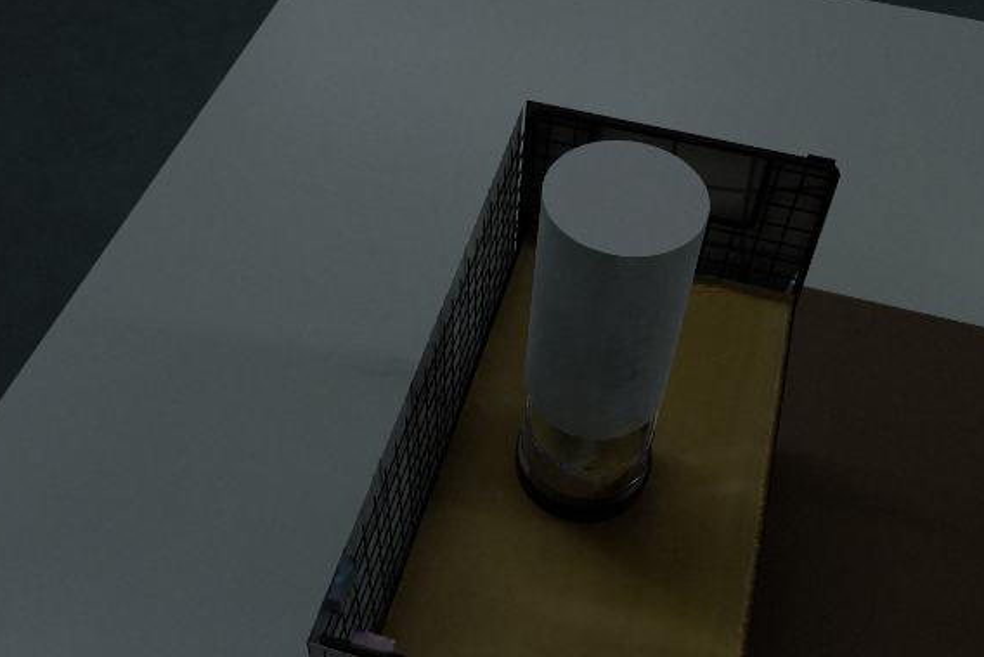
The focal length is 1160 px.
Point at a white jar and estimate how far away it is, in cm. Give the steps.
Pixel: (551, 468)
Endpoints: (514, 456), (651, 470)
Size in pixels = √((651 - 514)² + (470 - 456)²) = 138 px
Actual size ≈ 6.4 cm
Distance from the camera = focal length × actual size / size in pixels = 1160 × 6.4 / 138 = 53.8 cm
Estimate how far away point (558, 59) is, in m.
1.032
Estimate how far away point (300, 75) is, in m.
1.008
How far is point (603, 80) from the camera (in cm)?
101.4
